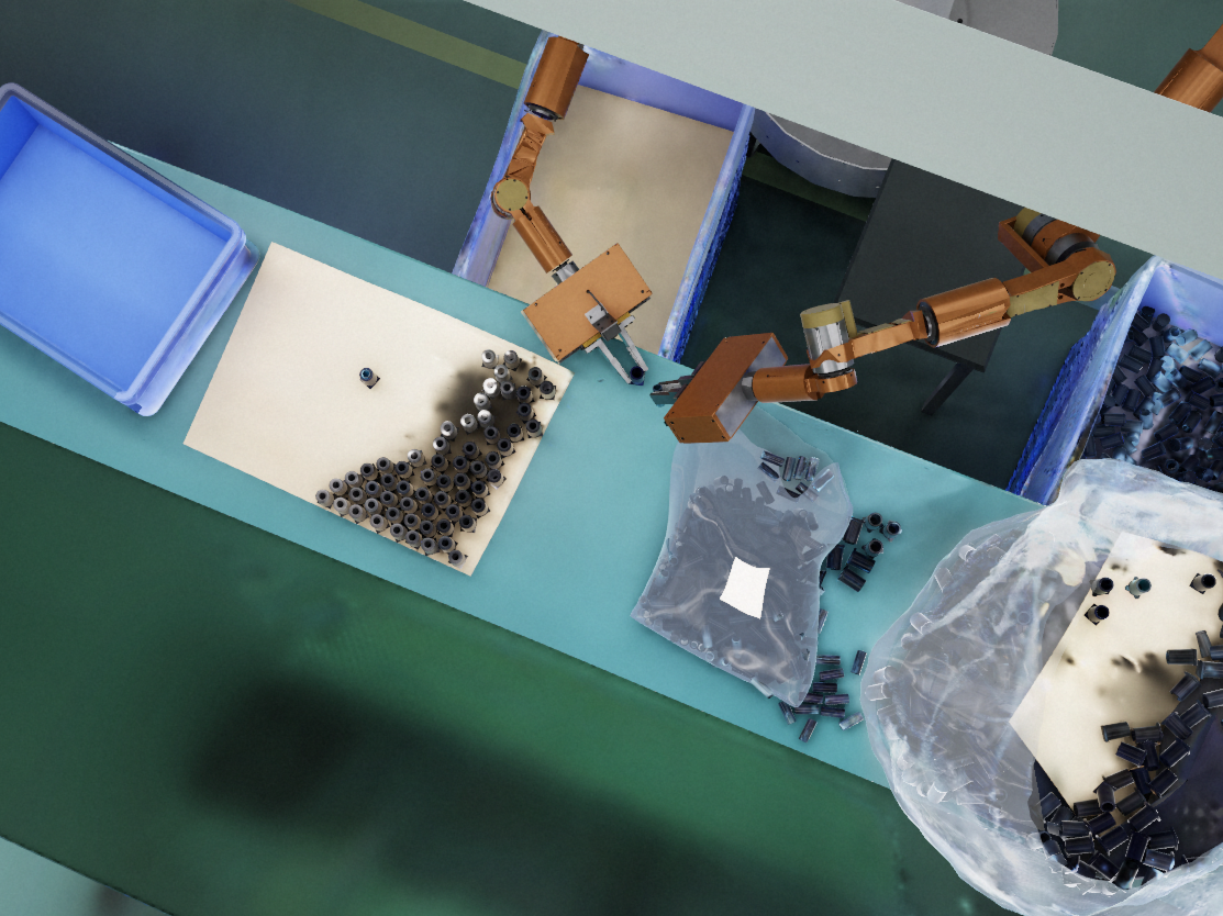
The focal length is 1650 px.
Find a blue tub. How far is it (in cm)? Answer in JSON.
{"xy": [136, 255], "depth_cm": 231.0}
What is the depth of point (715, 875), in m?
2.170
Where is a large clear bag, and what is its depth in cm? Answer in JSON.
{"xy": [975, 715], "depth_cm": 204.6}
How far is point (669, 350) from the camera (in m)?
2.480
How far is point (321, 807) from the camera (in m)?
2.216
